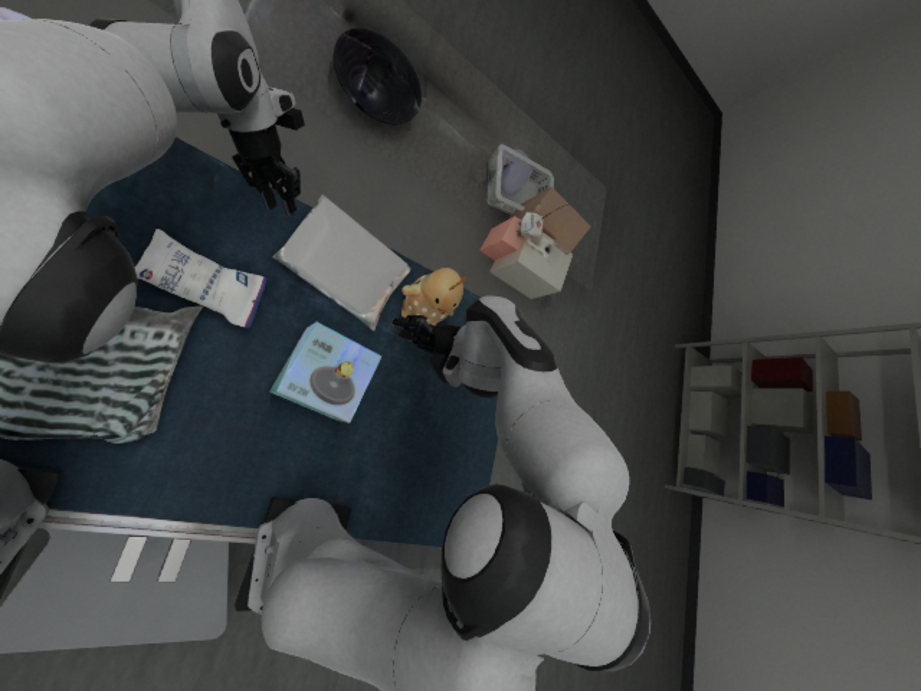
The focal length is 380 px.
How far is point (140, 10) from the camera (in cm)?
134.8
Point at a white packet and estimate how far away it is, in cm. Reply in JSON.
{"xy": [205, 290], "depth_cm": 72.2}
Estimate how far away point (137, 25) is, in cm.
46.2
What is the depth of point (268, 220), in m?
0.838
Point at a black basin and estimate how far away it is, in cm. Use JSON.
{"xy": [359, 58], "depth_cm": 176.5}
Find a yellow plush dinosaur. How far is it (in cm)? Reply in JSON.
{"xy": [430, 291], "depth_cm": 87.5}
